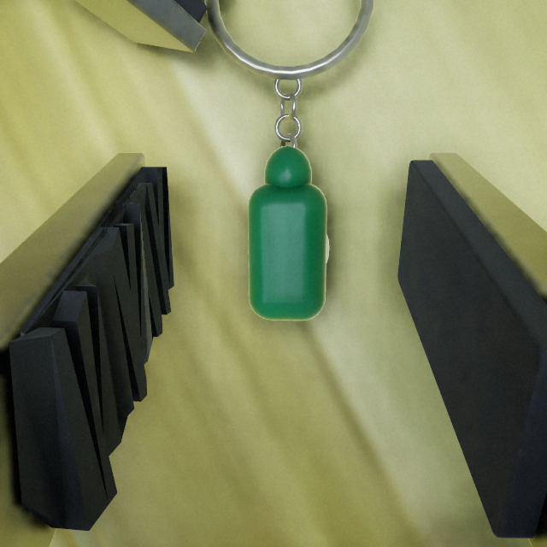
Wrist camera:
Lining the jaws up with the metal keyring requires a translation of 0.3 inches to the left and 0.8 inches up.
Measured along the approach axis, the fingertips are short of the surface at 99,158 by 0.9 inches.
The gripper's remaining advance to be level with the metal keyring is 0.7 inches.
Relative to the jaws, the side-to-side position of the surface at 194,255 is 0.6 inches to the left.
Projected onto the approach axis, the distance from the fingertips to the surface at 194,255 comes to 0.6 inches.
